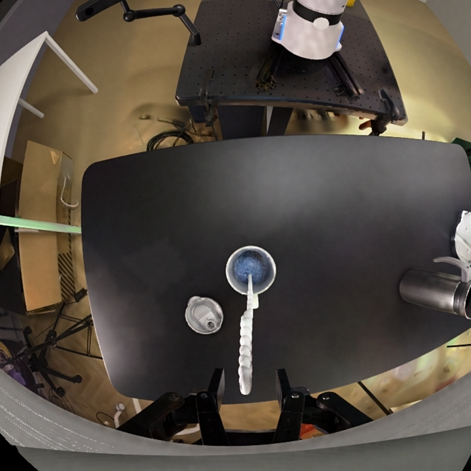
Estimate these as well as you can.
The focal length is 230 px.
**Fingertips to the silver cup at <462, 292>, what's the distance in cm?**
About 43.7 centimeters

**How far across, left or right, is the cup lid from the jaws in cm?**
Left: 12.1 centimeters

**pointing at the bottle brush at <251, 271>: required horizontal and vertical move
Give it in cm.**
Right: 0.3 centimeters, then up: 6.4 centimeters

**Estimate the vertical offset, in the tool frame, from the end-effector axis to the surface at <352, 273>. Give it in cm.**
Up: 3.9 centimeters

**Looking at the gripper, is the surface at <352, 273> off to its left or its right?**
Right

**How far must the end effector travel sideways and vertically to aim directly at the surface at <250, 256> in cm?**
Right: 0.1 centimeters, then up: 9.2 centimeters

